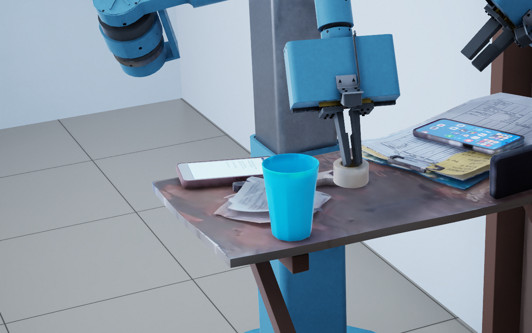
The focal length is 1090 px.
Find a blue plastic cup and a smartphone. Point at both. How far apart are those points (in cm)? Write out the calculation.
Blue plastic cup: pixel (285, 205), depth ≈ 137.0 cm
Smartphone: pixel (462, 136), depth ≈ 167.4 cm
Offset across the image ≈ 29.3 cm
Depth offset = 167.4 - 137.0 = 30.4 cm
Straight-line distance = √(offset across the image² + depth offset²) = √(29.3² + 30.4²) = 42.2 cm
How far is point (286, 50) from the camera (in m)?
1.43
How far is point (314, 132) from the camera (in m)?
2.02
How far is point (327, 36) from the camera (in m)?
1.44
